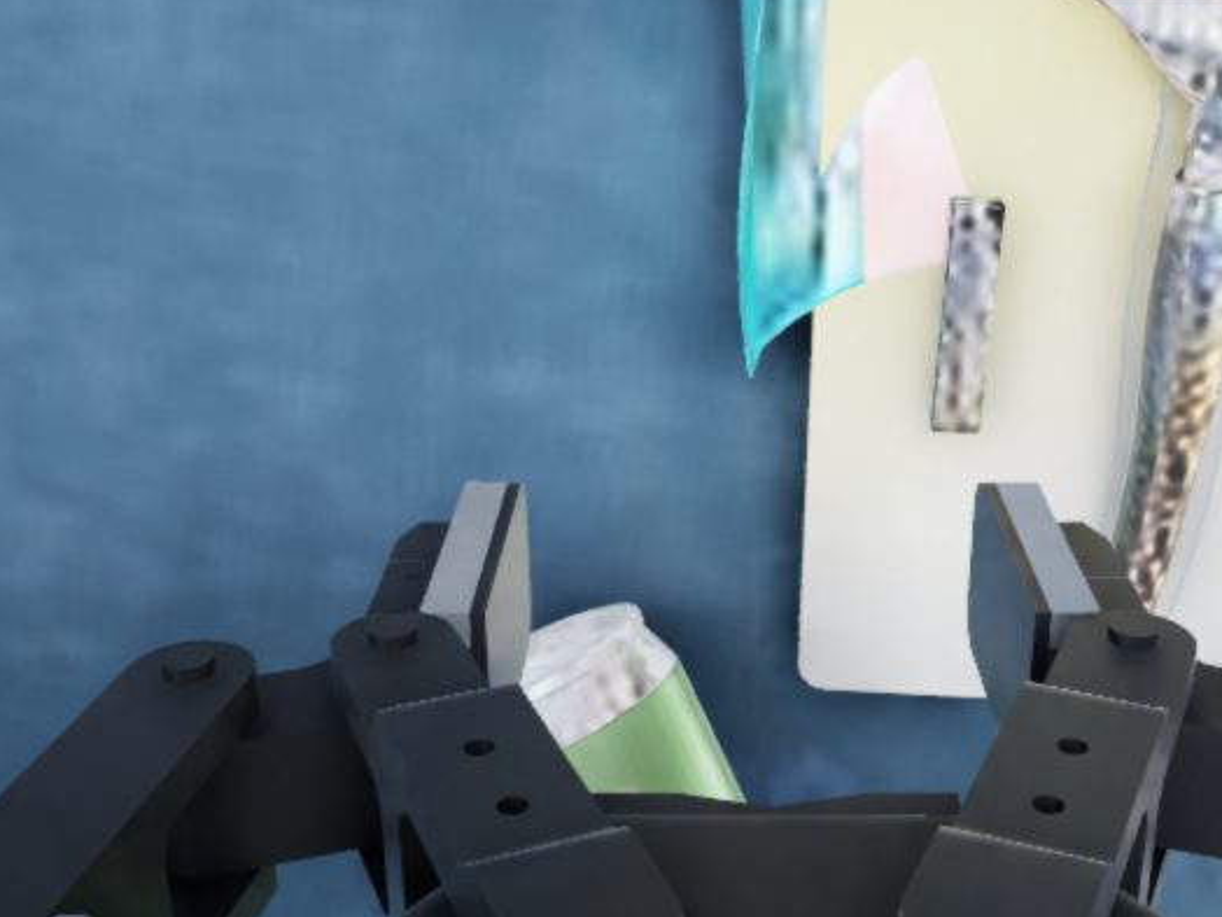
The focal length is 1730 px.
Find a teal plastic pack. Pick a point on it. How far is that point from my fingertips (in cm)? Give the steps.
Where the fingertips would meet: at (750, 564), depth ≈ 20.9 cm
Teal plastic pack: at (871, 185), depth ≈ 27.6 cm
Ahead = object depth - fingertip depth = 27.6 - 20.9 = 6.7 cm
Right of the fingertips ≈ 2.1 cm
Down from the fingertips ≈ -5.8 cm
Distance = sqrt(ahead^2 + right^2 + down^2) = sqrt(6.7^2 + 2.1^2 + (-5.8)^2) = 9.1 cm
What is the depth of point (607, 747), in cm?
27.1
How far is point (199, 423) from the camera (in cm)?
31.6
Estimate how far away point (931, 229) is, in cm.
27.9
